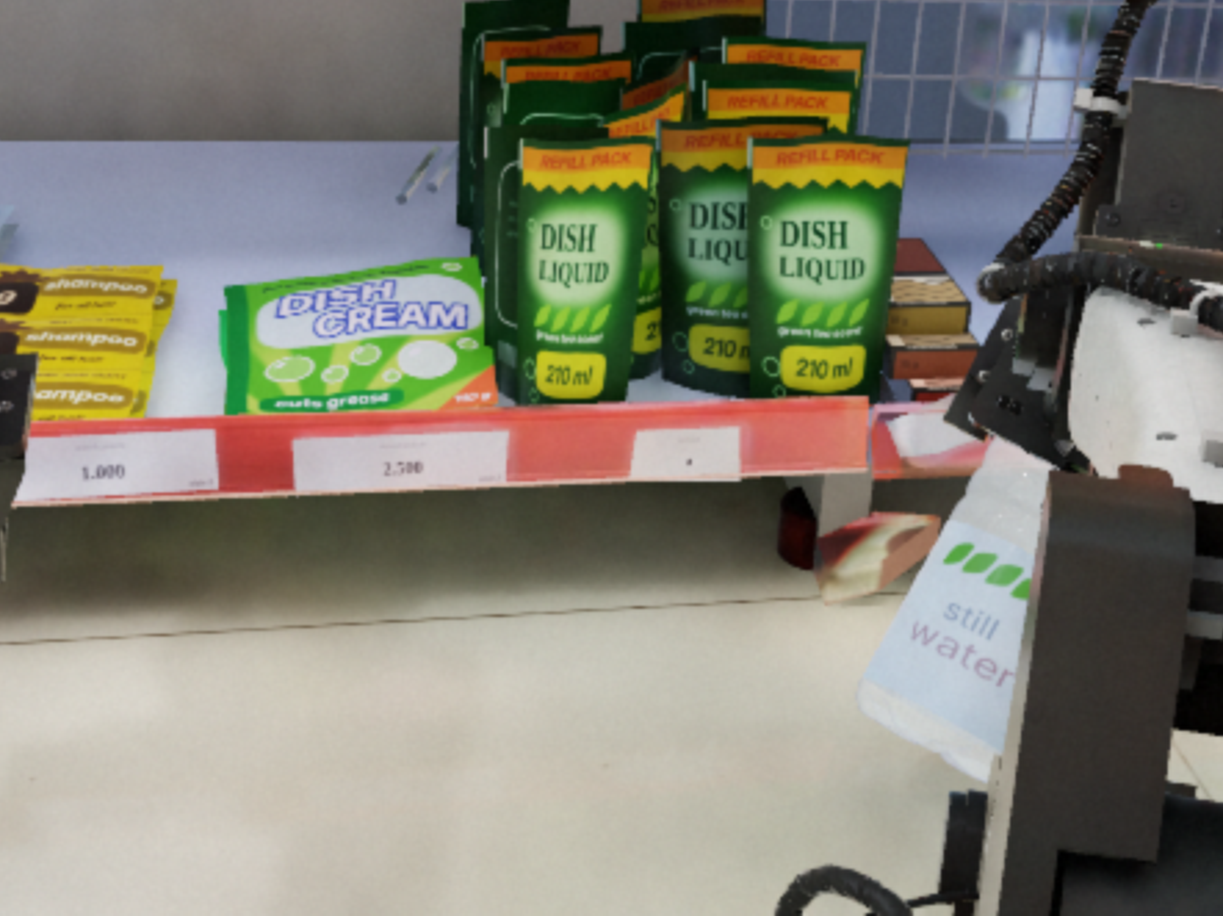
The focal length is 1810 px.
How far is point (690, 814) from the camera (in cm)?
82.7
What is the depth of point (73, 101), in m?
1.238
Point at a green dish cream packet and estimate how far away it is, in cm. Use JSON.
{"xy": [421, 336], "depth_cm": 93.3}
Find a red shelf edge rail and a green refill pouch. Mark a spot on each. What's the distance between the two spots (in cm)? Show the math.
Red shelf edge rail: at (560, 433), depth ≈ 90.8 cm
Green refill pouch: at (582, 220), depth ≈ 88.2 cm
Difference across the image ≈ 10.5 cm
Depth difference = 90.8 - 88.2 = 2.6 cm
Distance = sqrt(difference across the image^2 + depth difference^2) = sqrt(10.5^2 + 2.6^2) = 10.8 cm
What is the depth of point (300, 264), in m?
1.082
